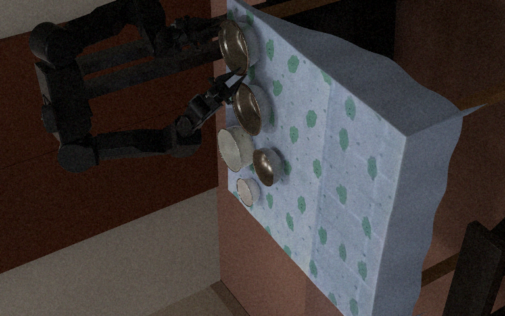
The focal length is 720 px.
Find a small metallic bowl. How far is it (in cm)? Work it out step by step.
Pixel: (264, 162)
Edges: (262, 148), (274, 184)
Apparent span = √((274 - 262)² + (184 - 148)²) = 38 px
Real span ≈ 12.3 cm
Depth = focal length × real span / apparent span = 720 × 12.3 / 38 = 233.1 cm
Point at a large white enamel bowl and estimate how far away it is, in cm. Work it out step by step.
Pixel: (242, 146)
Edges: (226, 128), (245, 166)
Apparent span = √((245 - 226)² + (166 - 128)²) = 42 px
Real span ≈ 14.7 cm
Depth = focal length × real span / apparent span = 720 × 14.7 / 42 = 252.0 cm
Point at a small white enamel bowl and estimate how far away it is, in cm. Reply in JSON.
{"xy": [247, 186], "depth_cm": 261.1}
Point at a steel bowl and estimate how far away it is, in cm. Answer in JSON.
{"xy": [256, 115], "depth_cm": 237.6}
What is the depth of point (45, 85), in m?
2.31
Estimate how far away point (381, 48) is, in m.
2.83
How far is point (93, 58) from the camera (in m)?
2.50
